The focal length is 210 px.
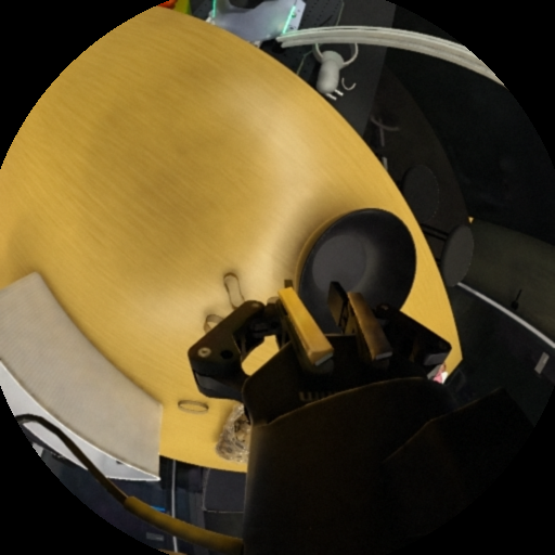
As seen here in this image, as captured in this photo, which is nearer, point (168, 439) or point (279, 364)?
point (279, 364)

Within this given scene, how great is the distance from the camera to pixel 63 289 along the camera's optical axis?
195mm

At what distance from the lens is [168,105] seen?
0.156 meters

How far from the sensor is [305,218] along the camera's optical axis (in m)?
0.245

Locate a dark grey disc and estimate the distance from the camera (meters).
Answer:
(455, 244), 0.847 meters

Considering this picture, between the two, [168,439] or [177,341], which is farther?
[168,439]

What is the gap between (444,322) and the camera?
0.423m

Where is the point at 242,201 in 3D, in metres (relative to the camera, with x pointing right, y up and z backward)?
(-0.040, 0.088, -0.222)

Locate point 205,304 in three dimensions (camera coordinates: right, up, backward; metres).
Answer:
(-0.095, -0.035, -0.258)

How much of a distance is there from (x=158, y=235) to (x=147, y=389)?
0.957 ft

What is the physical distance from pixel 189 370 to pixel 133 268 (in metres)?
0.184

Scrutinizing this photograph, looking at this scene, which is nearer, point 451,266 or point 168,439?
point 168,439

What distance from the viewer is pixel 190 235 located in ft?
0.731

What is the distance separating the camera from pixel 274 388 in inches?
2.68

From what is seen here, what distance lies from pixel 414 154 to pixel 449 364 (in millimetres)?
1568

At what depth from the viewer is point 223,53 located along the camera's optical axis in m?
0.139

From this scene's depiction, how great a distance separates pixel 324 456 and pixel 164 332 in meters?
0.292

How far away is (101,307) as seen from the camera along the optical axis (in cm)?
22.3
